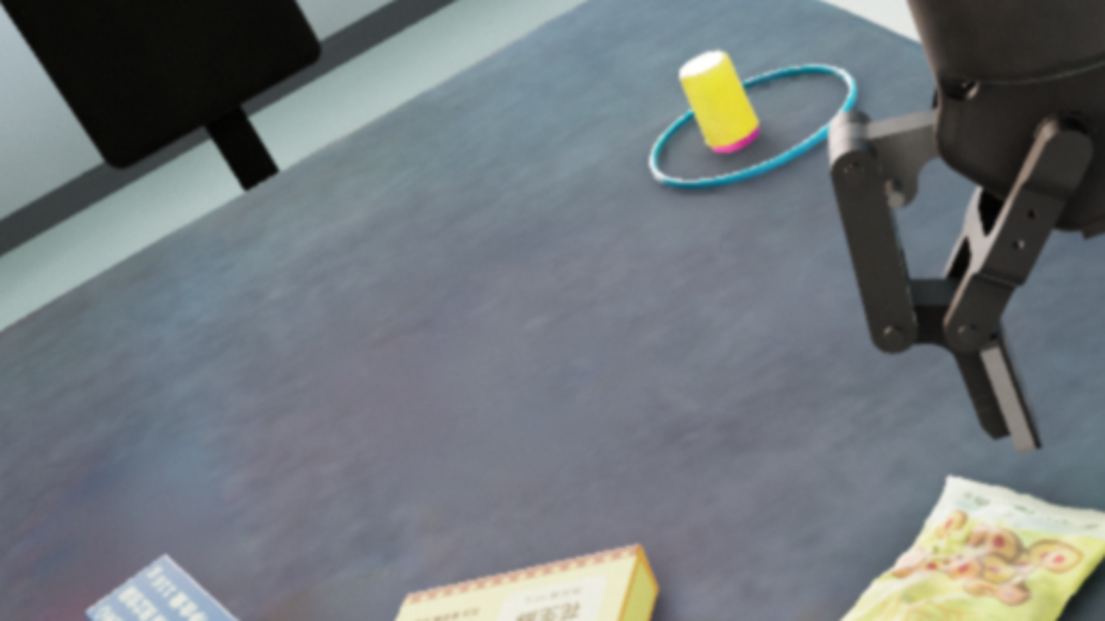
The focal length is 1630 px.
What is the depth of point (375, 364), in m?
1.021
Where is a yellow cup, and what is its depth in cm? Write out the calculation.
Location: (721, 80)
Edges: (697, 55), (736, 141)
Apparent size = √((736 − 697)² + (141 − 55)²) = 94 px
Physical size ≈ 6.1 cm
Distance from the camera = focal length × physical size / apparent size = 1630 × 6.1 / 94 = 105.8 cm
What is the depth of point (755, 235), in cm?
95.4
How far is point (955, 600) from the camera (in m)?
0.611
